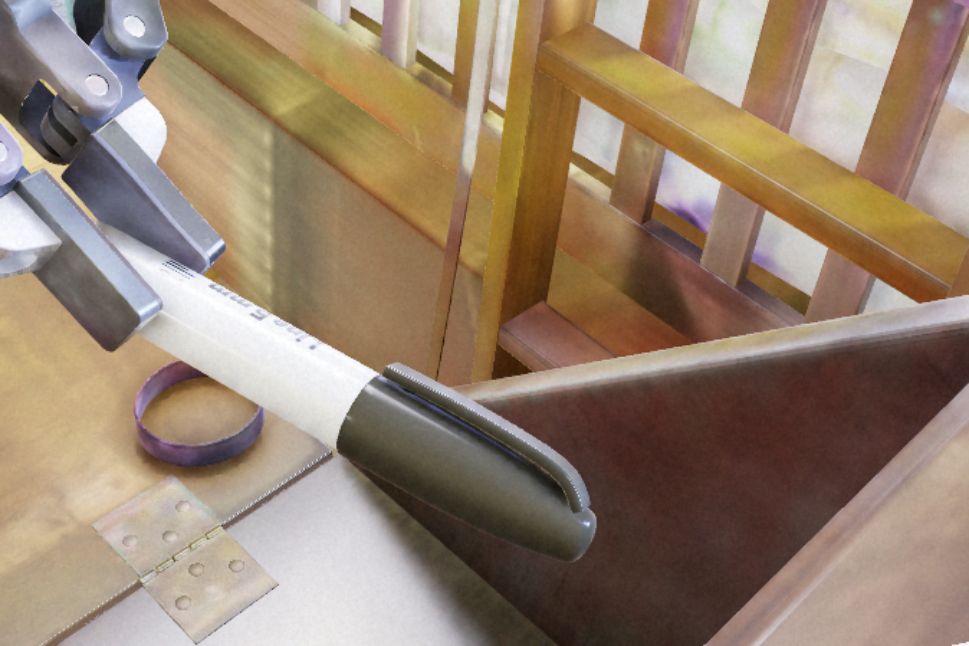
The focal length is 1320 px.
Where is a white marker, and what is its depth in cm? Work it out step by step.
Location: (304, 374)
Edge pixels: (195, 368), (236, 295)
Size in pixels = √((236 − 195)² + (368 − 295)²) = 84 px
True size ≈ 1.7 cm
Distance = focal length × true size ÷ size in pixels = 1320 × 1.7 ÷ 84 = 26.7 cm
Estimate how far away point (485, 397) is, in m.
0.47
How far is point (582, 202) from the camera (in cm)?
116.1
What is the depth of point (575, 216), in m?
1.18
